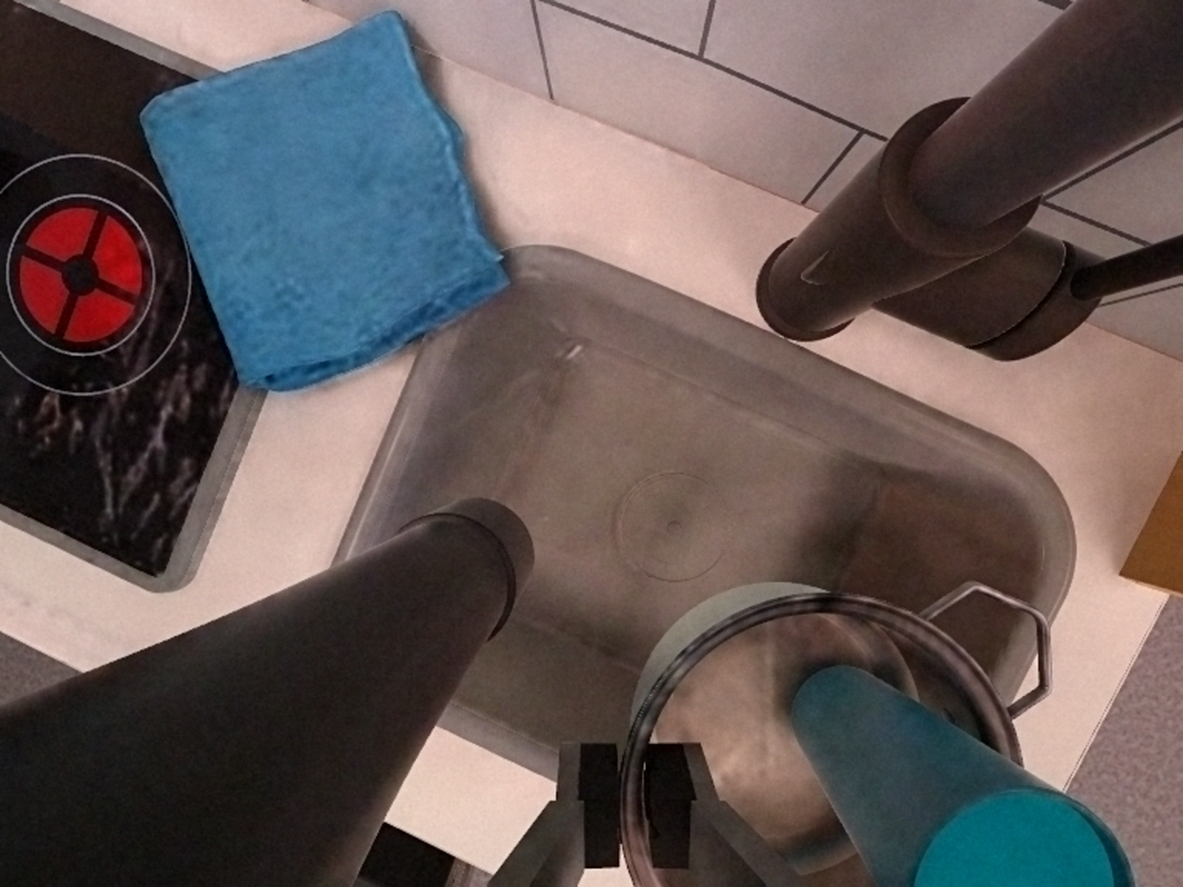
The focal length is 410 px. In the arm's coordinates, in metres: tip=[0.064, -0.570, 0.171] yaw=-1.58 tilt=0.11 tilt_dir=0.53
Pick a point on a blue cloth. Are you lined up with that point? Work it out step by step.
Blue cloth: at (325, 202)
Going straight down, the gripper lands at: (621, 597)
Gap right in the picture ≈ -0.105 m
Gap up in the picture ≈ 0.169 m
Picture right, in the arm's axes = (cos(yaw), sin(yaw)) = (cos(-1.58), sin(-1.58)) = (-0.009, -1.000)
Picture up, in the arm's axes = (-sin(yaw), cos(yaw)) = (1.000, -0.009)
Move = gap right × picture right + gap up × picture up = -0.105 × (-0.009, -1.000) + 0.169 × (1.000, -0.009) = (0.170, 0.103) m
Target = tip + move = (0.064, -0.570) + (0.170, 0.103) = (0.234, -0.467) m
Distance to move = √(0.170² + 0.103²) = 0.199 m
Lined up (within 0.02 m)? 0.199 ≥ 0.02, so no
